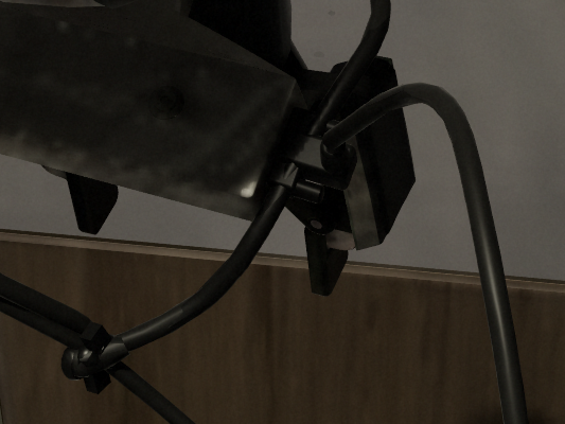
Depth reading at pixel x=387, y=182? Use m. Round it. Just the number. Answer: 0.6
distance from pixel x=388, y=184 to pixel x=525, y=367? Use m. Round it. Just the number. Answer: 0.6
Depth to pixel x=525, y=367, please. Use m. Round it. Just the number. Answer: 1.2
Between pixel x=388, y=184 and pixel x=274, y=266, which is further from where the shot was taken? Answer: pixel x=274, y=266
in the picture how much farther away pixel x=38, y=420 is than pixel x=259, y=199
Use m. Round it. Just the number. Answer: 0.8
